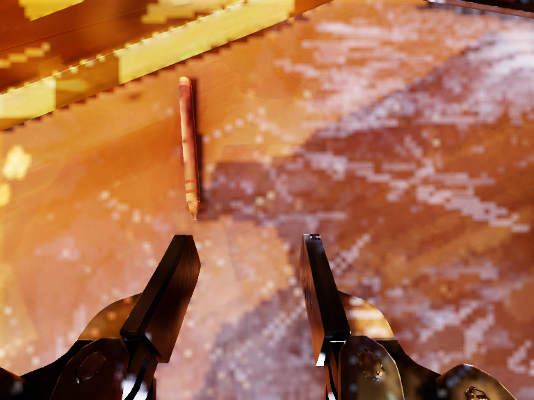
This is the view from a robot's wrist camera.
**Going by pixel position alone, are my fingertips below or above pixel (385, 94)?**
below

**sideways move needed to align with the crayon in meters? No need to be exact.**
0.04 m left

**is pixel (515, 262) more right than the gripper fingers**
yes

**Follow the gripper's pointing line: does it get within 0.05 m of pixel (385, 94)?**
no

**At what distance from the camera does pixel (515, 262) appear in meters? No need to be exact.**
0.12 m

